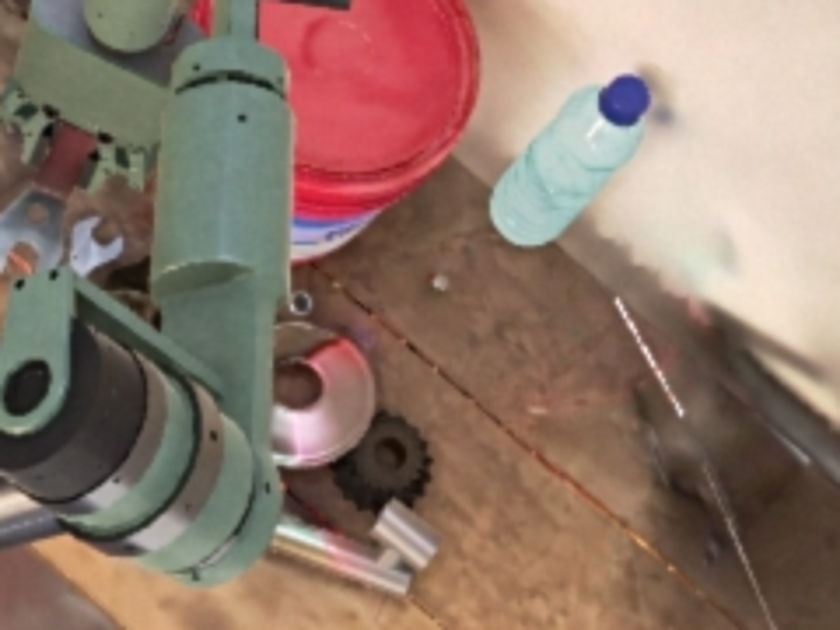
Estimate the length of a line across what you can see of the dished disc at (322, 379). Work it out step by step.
Physical size ≈ 10.2 cm
Endpoints: (322, 326), (322, 465)
Apparent size = 465 - 326 = 139 px
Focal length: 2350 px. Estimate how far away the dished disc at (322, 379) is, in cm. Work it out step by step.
Depth = focal length · physical size / apparent size = 2350 · 10.2 / 139 = 172.4 cm
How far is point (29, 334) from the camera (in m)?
0.912
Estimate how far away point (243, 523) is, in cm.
96.1
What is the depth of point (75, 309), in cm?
93.7
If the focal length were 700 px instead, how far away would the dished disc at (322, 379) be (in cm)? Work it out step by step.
Depth = focal length · physical size / apparent size = 700 · 10.2 / 139 = 51.4 cm
